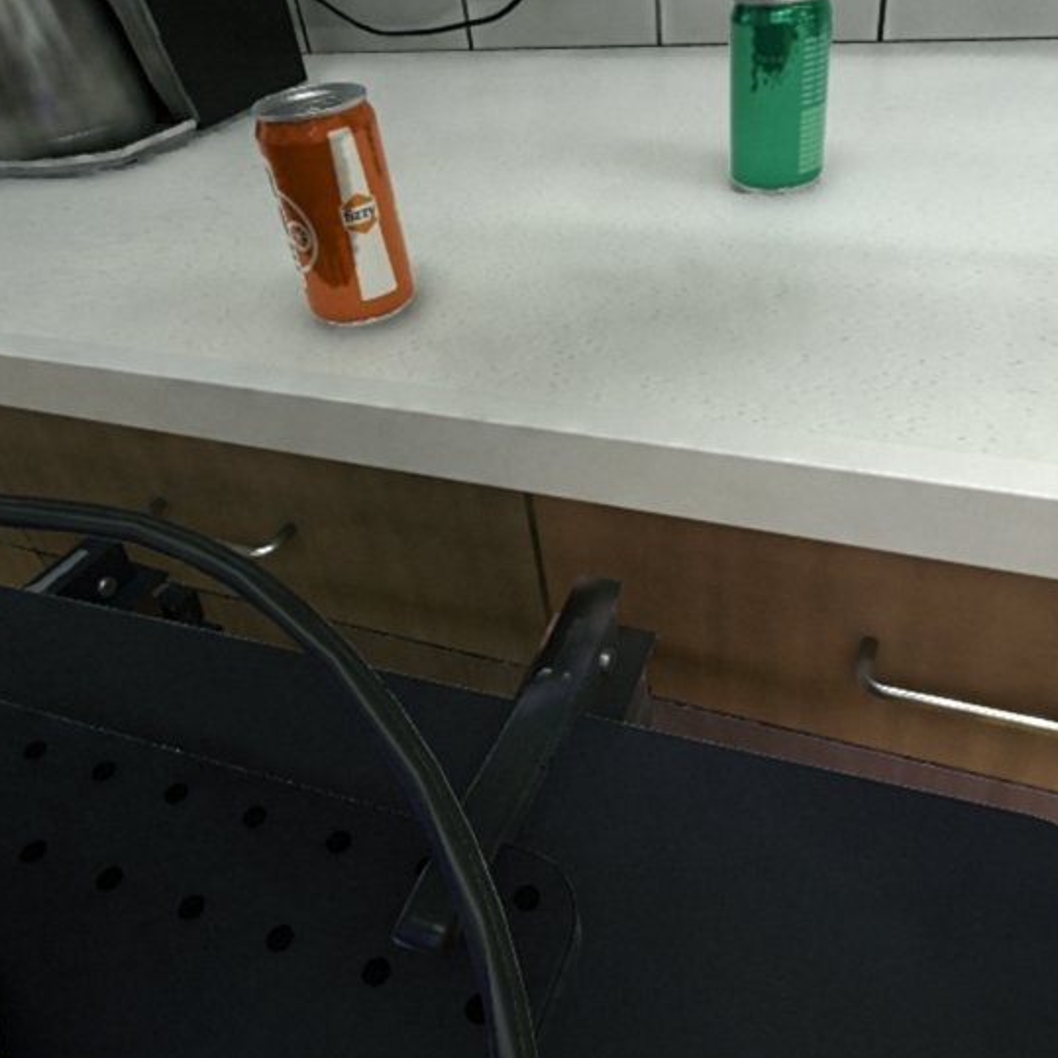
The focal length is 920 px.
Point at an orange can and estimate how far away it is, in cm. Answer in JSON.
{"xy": [342, 232], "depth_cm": 44.1}
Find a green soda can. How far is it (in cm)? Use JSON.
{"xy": [790, 103], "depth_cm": 52.0}
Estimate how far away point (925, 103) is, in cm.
66.3
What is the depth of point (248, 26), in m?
0.820
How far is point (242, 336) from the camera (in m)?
0.482
